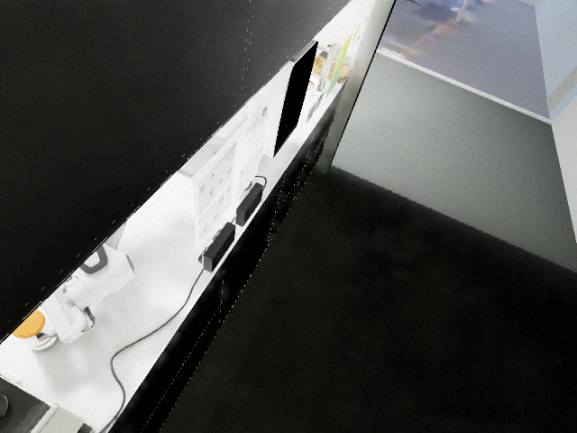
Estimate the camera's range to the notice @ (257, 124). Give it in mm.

930

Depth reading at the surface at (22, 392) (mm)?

706

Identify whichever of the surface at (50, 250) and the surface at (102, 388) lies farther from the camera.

surface at (102, 388)

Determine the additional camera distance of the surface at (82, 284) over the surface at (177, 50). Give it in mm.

487

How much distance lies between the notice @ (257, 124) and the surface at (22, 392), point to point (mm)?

817

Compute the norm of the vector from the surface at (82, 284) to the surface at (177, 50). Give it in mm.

776

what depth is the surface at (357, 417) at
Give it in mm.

1842

